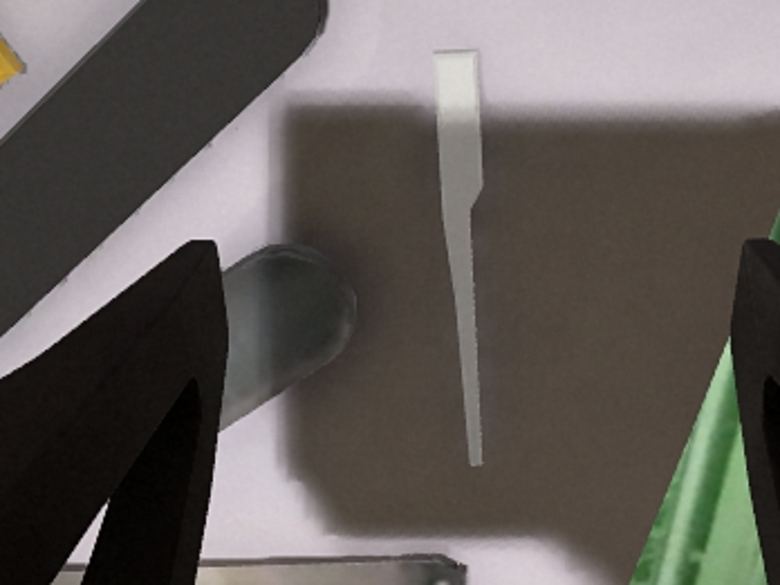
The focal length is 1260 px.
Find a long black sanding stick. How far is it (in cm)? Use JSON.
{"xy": [84, 151], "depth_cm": 17.9}
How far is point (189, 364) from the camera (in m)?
0.117
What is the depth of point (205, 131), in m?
0.180
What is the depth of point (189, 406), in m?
0.122
